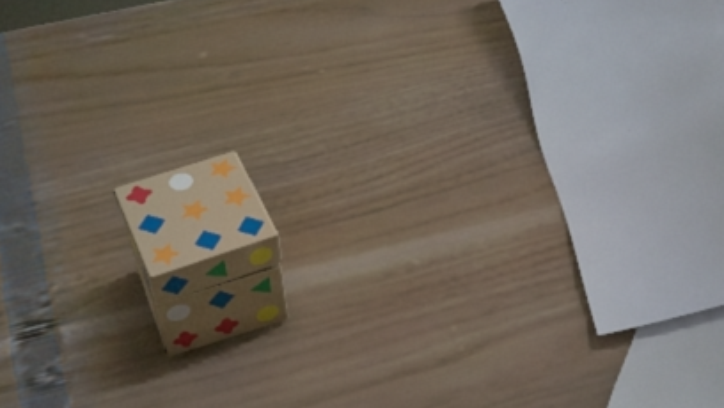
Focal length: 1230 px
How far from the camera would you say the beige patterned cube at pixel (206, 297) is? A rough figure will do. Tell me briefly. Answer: 51 cm.
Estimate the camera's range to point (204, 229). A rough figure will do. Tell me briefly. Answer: It's roughly 51 cm from the lens.
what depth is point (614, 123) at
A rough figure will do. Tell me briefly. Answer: I'd say 61 cm.
